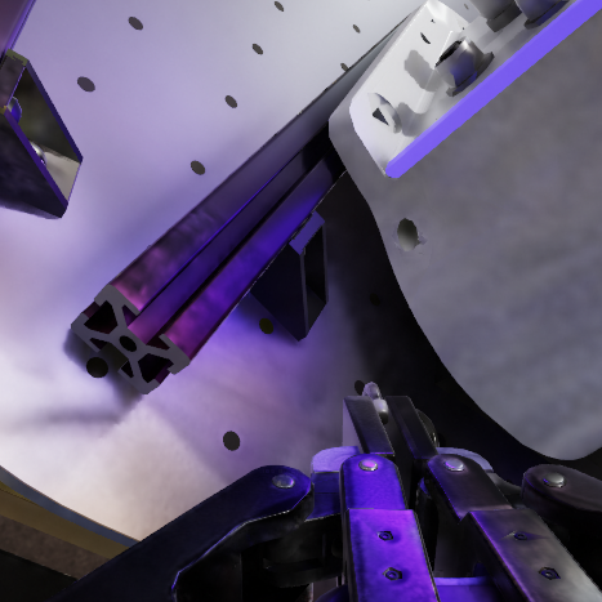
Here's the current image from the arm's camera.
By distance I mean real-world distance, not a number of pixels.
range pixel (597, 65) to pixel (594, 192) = 3.1 cm
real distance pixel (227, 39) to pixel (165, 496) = 17.8 cm
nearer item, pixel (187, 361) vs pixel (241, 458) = pixel (187, 361)
